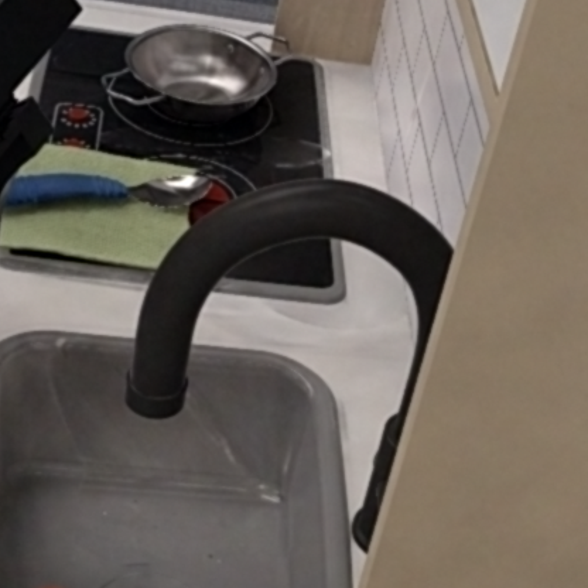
camera depth of point x=318, y=95 - 1007 mm
depth of point x=236, y=126 - 958 mm
measured depth of the spoon located at x=174, y=195 - 876 mm
depth at point x=510, y=563 - 493 mm
the silver metal cookware located at x=184, y=85 depth (from camera) - 984 mm
point x=55, y=556 distance from lens - 741 mm
estimated depth of point x=61, y=236 - 824 mm
